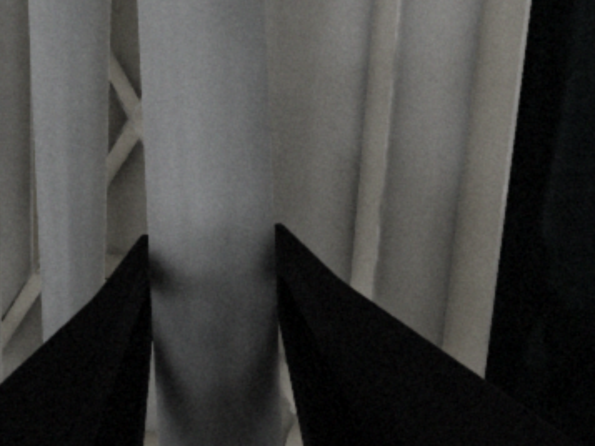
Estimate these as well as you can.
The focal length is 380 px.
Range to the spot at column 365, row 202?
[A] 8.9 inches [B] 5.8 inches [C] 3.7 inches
[A]
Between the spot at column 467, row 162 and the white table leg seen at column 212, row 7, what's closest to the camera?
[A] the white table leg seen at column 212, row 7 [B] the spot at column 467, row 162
[A]
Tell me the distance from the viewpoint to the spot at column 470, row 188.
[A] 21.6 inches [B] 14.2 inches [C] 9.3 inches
[C]
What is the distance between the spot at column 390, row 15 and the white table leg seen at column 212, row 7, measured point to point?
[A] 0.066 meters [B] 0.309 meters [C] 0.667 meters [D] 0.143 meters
[D]
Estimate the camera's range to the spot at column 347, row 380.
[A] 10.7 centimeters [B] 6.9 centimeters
[B]
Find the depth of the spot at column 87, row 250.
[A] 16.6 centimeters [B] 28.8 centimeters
[A]
